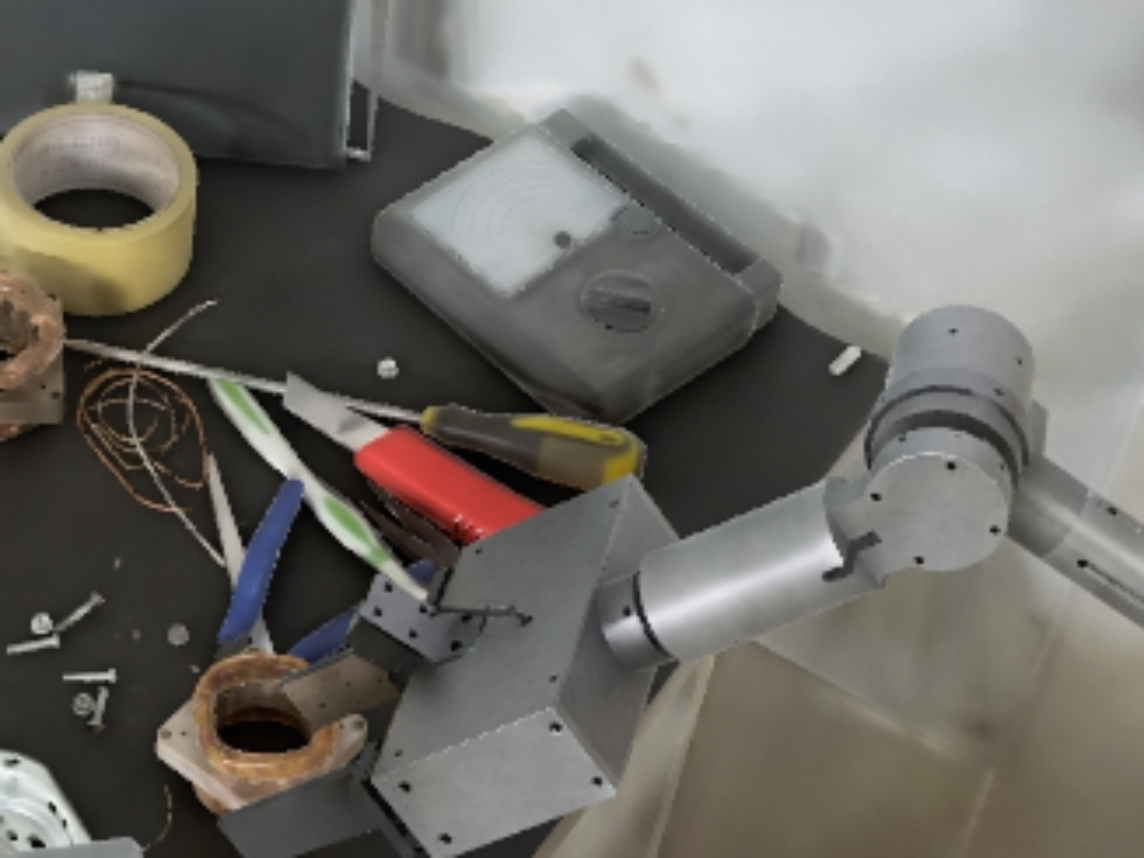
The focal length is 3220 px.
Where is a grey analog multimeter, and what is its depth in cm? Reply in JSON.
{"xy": [648, 288], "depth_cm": 156.8}
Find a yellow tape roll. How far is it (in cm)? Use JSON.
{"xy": [131, 169], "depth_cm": 160.3}
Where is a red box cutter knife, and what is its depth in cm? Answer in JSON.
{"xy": [383, 457], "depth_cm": 150.8}
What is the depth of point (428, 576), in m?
1.48
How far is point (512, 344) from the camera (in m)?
1.55
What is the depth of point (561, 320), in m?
1.55
